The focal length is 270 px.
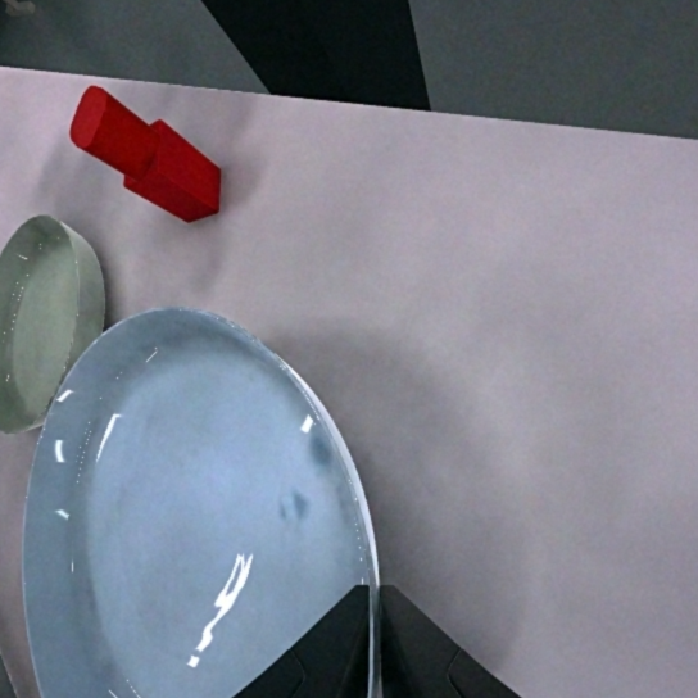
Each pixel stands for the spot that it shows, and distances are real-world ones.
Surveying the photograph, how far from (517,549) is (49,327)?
389mm

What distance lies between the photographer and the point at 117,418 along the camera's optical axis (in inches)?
6.00

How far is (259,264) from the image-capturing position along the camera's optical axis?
0.172m

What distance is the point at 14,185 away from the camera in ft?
1.213

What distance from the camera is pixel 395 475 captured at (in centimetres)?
11.6

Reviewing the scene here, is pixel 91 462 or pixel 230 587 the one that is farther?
pixel 91 462

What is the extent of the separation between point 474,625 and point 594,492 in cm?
6.8

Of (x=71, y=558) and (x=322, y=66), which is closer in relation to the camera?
(x=71, y=558)

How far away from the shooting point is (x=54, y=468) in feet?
0.495

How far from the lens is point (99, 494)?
5.94 inches

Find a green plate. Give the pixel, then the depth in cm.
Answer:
(23, 303), 31.0 cm

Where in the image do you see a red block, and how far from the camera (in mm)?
(94, 127), 148 mm

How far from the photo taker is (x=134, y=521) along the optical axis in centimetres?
13.5

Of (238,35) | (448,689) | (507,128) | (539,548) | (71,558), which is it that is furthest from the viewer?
(238,35)

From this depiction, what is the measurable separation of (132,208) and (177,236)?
68 mm

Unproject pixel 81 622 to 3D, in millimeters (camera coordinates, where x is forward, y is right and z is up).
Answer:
(136, -127, -133)

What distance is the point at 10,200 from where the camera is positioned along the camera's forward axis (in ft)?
1.212

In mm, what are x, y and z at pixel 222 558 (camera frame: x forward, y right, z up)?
(108, -48, -84)

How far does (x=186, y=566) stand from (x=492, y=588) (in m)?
0.124
